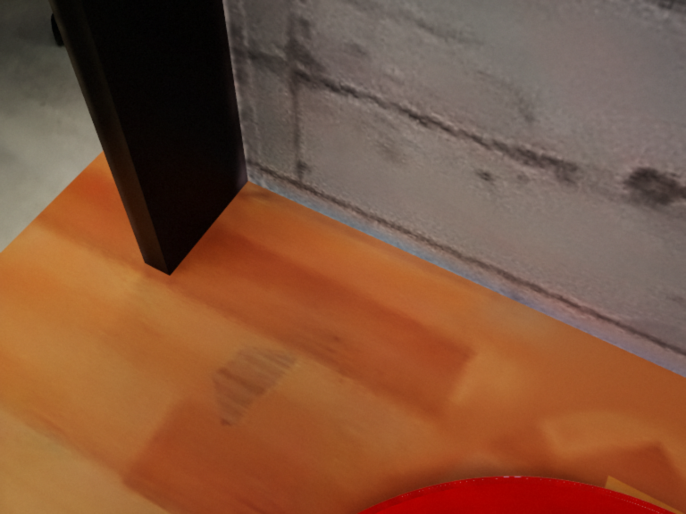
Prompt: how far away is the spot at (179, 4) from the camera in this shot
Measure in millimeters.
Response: 175 mm

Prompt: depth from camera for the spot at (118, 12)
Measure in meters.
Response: 0.157 m

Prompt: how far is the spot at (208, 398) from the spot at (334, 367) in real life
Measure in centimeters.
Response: 4.1 cm

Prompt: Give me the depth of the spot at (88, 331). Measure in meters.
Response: 0.220 m

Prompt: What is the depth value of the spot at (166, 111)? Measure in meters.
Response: 0.190 m

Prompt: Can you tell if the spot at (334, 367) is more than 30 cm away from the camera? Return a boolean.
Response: False

